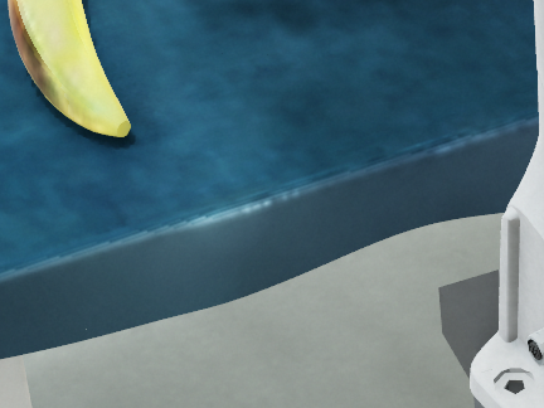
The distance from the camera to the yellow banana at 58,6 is 5.2 feet.
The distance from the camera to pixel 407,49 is 5.3 feet.
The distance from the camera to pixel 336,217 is 5.1 feet.
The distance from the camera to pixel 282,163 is 5.1 feet.
